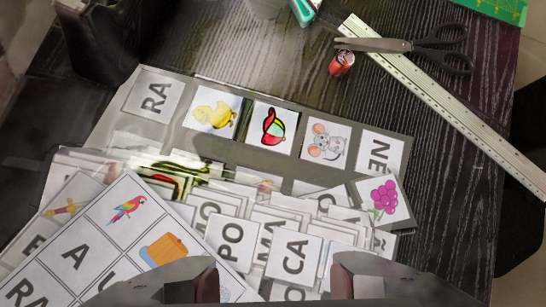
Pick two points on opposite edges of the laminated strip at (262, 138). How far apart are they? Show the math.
Actual size ≈ 31.7 cm
Endpoints: (111, 100), (406, 175)
Size in pixels = √((406 − 111)² + (175 − 100)²) = 304 px
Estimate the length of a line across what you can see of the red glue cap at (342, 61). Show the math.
Actual size ≈ 3.5 cm
Endpoints: (331, 75), (350, 51)
Size in pixels = √((350 − 331)² + (75 − 51)²) = 31 px
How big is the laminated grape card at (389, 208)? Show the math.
Actual size ≈ 6.2 cm
Endpoints: (373, 174), (399, 229)
Size in pixels = √((399 − 373)² + (229 − 174)²) = 61 px
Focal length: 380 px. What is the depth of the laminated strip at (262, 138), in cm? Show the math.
Depth = focal length × actual size ÷ size in pixels = 380 × 31.7 ÷ 304 = 39.6 cm
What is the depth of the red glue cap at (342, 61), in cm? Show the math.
Depth = focal length × actual size ÷ size in pixels = 380 × 3.5 ÷ 31 = 42.9 cm
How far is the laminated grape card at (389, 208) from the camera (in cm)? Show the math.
Depth = focal length × actual size ÷ size in pixels = 380 × 6.2 ÷ 61 = 38.6 cm
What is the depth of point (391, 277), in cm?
14.6
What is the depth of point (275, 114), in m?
0.401
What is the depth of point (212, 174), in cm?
37.0
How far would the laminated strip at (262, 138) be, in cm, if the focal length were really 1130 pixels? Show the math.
Depth = focal length × actual size ÷ size in pixels = 1130 × 31.7 ÷ 304 = 117.8 cm
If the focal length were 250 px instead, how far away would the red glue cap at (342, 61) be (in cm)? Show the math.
Depth = focal length × actual size ÷ size in pixels = 250 × 3.5 ÷ 31 = 28.2 cm
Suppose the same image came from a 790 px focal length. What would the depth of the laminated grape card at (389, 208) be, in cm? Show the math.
Depth = focal length × actual size ÷ size in pixels = 790 × 6.2 ÷ 61 = 80.3 cm
